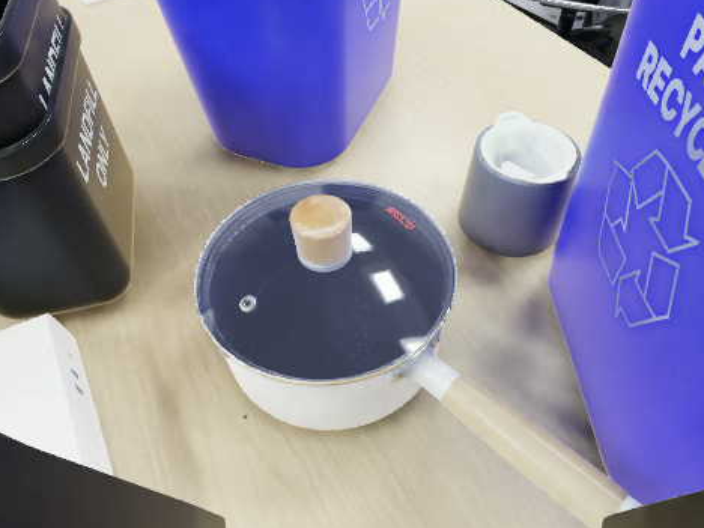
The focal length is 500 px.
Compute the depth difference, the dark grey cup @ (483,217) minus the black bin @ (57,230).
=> 0.084 m
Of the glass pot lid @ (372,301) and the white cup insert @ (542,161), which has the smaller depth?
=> the glass pot lid
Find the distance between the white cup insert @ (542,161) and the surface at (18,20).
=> 0.375 m
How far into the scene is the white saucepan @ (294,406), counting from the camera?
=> 0.314 m
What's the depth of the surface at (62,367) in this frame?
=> 0.332 m
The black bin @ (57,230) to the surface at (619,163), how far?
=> 0.346 m
